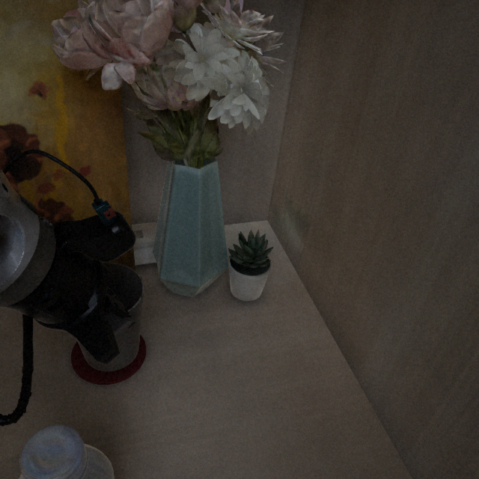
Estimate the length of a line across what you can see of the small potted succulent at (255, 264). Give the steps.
Real size ≈ 5.9 cm
Opposite edges: (229, 264), (271, 264)
Size in pixels = 271 - 229 = 42 px
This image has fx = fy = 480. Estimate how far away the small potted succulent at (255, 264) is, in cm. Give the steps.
Distance from the camera = focal length × real size / size in pixels = 480 × 5.9 / 42 = 67.4 cm
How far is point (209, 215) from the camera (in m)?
0.589
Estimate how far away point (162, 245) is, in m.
0.611
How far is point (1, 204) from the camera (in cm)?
28.3
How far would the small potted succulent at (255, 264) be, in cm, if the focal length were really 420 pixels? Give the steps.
Distance from the camera = focal length × real size / size in pixels = 420 × 5.9 / 42 = 59.0 cm
